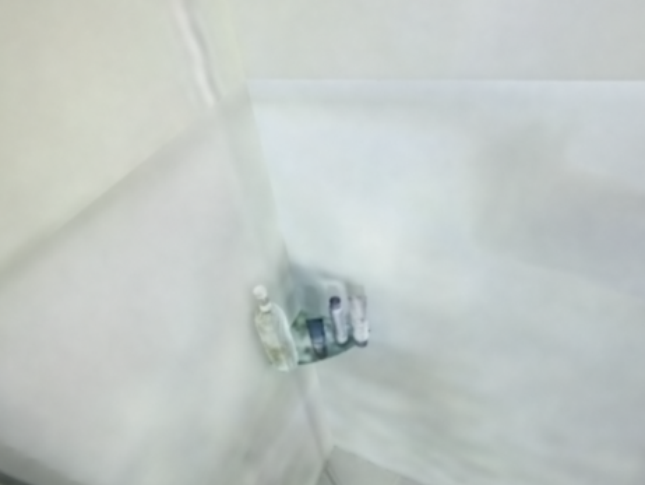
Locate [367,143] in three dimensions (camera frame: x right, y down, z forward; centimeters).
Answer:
(7.6, -17.4, 72.6)

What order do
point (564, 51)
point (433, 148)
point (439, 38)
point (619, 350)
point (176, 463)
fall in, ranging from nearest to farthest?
point (564, 51)
point (439, 38)
point (433, 148)
point (176, 463)
point (619, 350)

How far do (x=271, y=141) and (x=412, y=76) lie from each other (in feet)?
1.020

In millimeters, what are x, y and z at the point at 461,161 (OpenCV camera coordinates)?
(225, -128, 679)

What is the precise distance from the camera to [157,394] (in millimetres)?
652

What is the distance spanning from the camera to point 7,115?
380mm

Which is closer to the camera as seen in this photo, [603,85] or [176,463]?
[603,85]

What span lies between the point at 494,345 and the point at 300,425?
0.842 m

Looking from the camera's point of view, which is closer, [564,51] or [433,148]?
[564,51]

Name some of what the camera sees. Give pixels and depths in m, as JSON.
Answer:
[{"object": "bottle", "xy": [286, 362], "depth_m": 1.002}]

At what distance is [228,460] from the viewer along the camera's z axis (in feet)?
3.100

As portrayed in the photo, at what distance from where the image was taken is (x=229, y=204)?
76.0 cm

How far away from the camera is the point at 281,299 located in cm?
105.6

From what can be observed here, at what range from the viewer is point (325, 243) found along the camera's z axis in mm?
949

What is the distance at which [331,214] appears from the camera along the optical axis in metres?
0.877

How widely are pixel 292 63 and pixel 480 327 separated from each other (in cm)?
70.2

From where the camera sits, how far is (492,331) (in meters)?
0.914

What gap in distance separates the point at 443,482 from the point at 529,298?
4.306 feet
